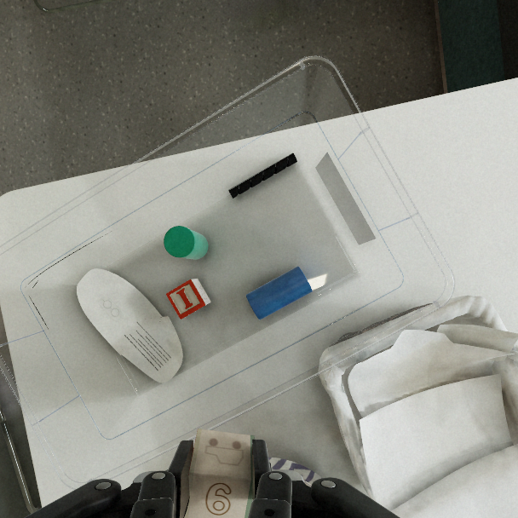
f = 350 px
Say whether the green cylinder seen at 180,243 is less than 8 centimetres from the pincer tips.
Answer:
No.
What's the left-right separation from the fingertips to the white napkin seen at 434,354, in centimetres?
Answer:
Right by 15.9 centimetres.
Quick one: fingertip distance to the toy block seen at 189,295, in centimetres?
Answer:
18.9 centimetres.
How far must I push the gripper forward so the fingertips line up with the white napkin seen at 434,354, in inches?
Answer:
3.7 inches.
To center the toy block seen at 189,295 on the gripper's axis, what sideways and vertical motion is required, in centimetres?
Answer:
Left by 4.2 centimetres / up by 8.6 centimetres.
